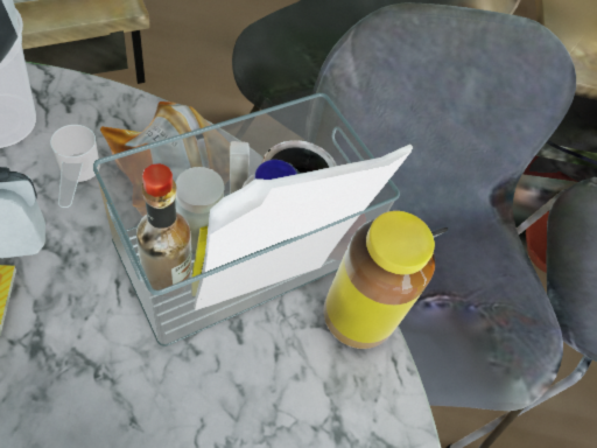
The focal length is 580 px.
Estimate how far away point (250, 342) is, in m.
0.589
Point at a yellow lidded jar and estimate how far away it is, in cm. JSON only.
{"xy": [358, 289], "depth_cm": 50.8}
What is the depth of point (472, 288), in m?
0.993
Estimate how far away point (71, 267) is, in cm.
60.4
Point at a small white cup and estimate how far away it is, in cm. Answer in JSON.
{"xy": [69, 148], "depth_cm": 67.0}
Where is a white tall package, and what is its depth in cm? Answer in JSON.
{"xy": [273, 211], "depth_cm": 44.0}
